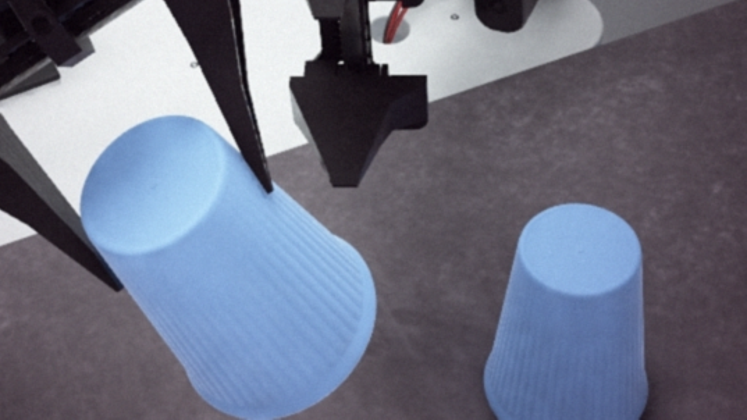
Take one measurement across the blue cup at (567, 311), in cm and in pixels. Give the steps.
Real size ~ 6.5 cm
Edge pixels: (501, 311), (642, 311)
Size in pixels = 642 - 501 = 141 px
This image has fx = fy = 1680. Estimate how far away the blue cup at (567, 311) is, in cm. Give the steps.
Distance = focal length * real size / size in pixels = 1680 * 6.5 / 141 = 77.4 cm
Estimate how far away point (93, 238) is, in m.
0.55
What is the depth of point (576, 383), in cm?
76.6
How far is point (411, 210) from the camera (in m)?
0.91
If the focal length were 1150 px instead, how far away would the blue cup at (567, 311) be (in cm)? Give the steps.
Distance = focal length * real size / size in pixels = 1150 * 6.5 / 141 = 53.0 cm
